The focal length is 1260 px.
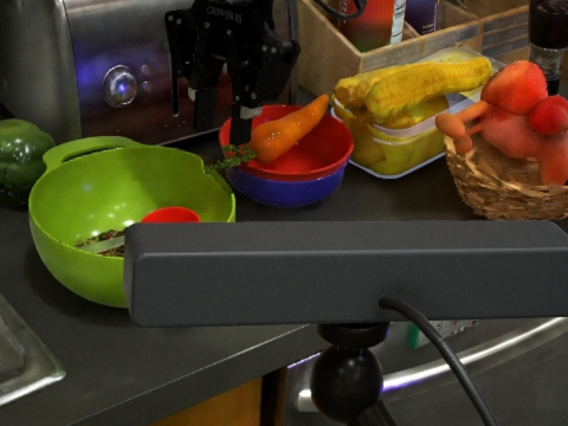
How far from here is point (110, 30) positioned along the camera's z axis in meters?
1.274

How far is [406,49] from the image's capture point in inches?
57.55

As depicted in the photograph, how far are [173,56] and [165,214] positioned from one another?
0.163 m

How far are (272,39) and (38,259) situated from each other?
33.4cm

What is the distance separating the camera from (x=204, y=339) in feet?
3.665

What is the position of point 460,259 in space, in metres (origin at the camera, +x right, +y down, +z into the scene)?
(0.066, 0.018, 0.469)

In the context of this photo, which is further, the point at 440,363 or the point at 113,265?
the point at 440,363

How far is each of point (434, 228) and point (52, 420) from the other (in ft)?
2.000

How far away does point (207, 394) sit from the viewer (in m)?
1.103

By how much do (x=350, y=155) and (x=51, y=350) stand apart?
16.44 inches

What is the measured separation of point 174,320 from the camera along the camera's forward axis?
452mm

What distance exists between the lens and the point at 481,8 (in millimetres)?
1653

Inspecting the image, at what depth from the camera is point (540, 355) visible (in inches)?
55.97

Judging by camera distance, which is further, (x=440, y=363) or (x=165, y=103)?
(x=165, y=103)

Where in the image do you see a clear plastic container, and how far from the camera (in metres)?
(402, 147), 1.324 metres

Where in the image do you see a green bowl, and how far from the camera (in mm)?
(140, 188), 1228 mm

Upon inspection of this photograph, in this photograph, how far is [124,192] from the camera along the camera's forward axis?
1.227 metres

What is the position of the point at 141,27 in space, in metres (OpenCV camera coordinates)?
(-0.146, -0.190, 1.292)
